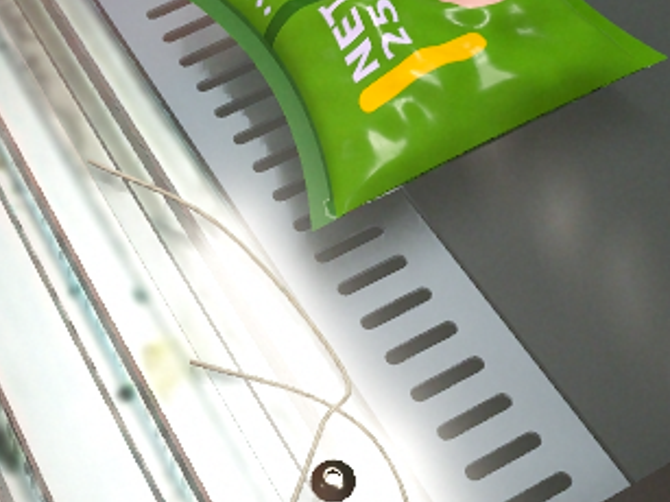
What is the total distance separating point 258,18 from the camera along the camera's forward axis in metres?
0.304

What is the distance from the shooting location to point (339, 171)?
0.276 m

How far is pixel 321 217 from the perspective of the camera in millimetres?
272

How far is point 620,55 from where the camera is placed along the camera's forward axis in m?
0.293

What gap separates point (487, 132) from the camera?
28.3cm

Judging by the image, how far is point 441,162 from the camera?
28.0 cm

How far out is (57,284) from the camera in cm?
29.6

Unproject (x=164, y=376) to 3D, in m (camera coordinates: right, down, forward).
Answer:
(-0.039, 0.029, 0.270)

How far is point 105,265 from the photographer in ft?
0.946

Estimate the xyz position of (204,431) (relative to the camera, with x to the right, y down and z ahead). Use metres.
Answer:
(-0.029, 0.040, 0.262)

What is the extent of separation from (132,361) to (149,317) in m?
0.012

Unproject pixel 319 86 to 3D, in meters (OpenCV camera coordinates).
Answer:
(-0.004, -0.040, 0.286)

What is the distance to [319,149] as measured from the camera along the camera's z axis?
11.15 inches
